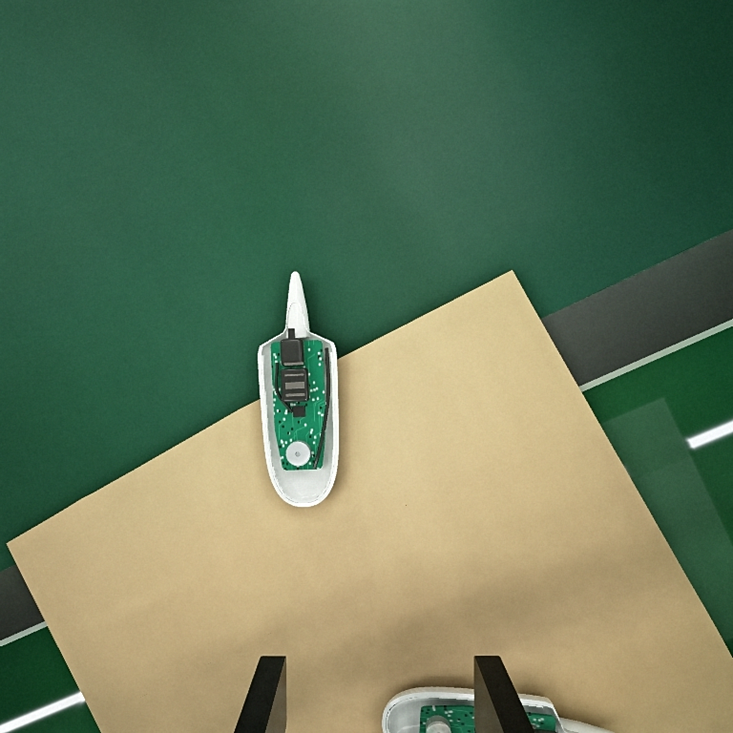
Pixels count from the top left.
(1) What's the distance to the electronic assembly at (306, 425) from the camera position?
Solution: 7.6 inches
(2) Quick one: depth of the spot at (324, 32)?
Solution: 8.2 inches
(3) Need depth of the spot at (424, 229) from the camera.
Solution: 8.1 inches
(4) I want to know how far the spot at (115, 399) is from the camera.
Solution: 8.6 inches
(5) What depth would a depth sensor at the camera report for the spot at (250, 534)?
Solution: 8.2 inches
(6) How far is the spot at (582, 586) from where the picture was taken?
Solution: 7.7 inches
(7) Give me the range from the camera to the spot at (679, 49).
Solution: 7.7 inches
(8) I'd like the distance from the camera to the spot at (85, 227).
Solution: 8.6 inches
